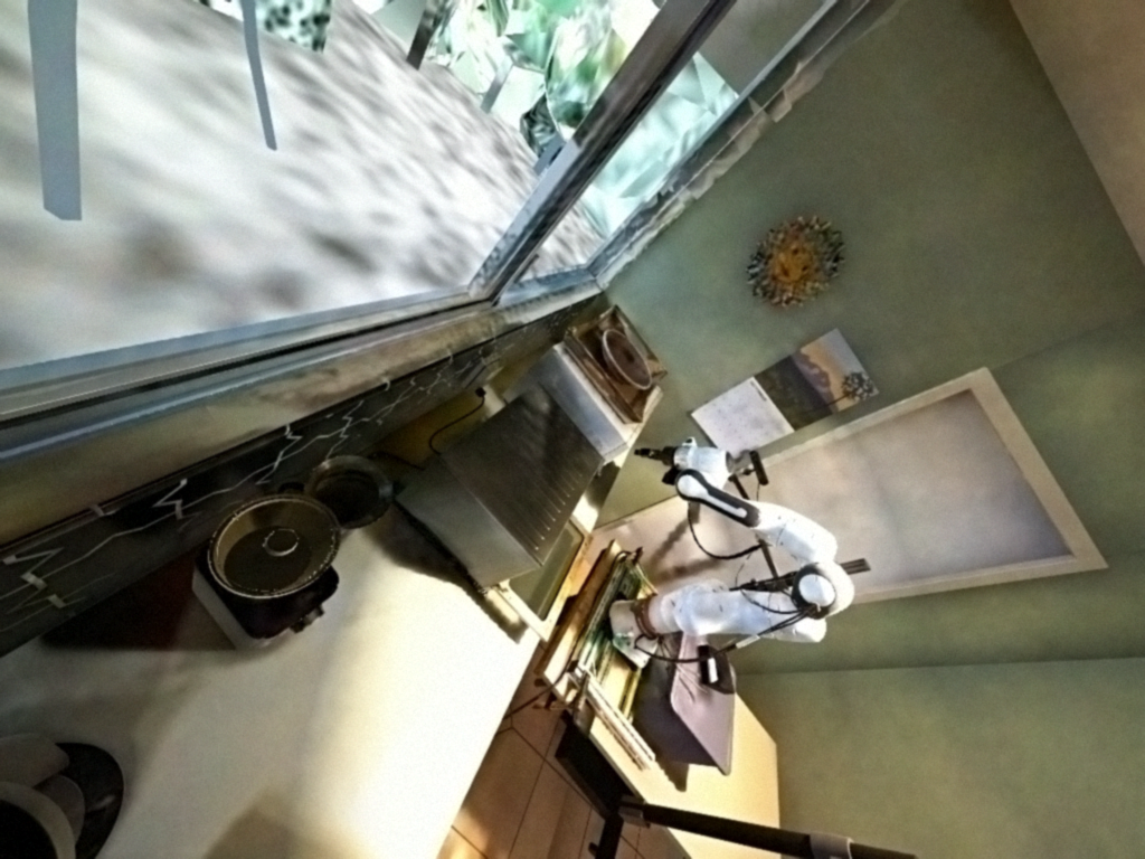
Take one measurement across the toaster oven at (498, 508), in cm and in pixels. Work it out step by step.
Actual size ≈ 47.6 cm
Edge pixels: (446, 559), (580, 429)
Size in the image = √((580 - 446)² + (559 - 429)²) = 187 px
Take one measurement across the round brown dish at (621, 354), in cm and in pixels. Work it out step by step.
Actual size ≈ 24.3 cm
Edge pixels: (603, 332), (646, 389)
Size in the image = √((646 - 603)² + (389 - 332)²) = 71 px
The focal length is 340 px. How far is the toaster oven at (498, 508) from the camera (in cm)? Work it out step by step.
Depth = focal length · actual size / size in the image = 340 · 47.6 / 187 = 86.5 cm
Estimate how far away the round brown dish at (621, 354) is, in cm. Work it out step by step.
Depth = focal length · actual size / size in the image = 340 · 24.3 / 71 = 116.4 cm
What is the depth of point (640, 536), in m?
2.09
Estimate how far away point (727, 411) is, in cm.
150.9
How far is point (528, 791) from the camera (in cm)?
150.3
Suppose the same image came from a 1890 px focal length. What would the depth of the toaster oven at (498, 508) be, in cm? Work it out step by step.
Depth = focal length · actual size / size in the image = 1890 · 47.6 / 187 = 481.1 cm
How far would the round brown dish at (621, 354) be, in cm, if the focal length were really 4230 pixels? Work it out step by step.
Depth = focal length · actual size / size in the image = 4230 · 24.3 / 71 = 1447.7 cm
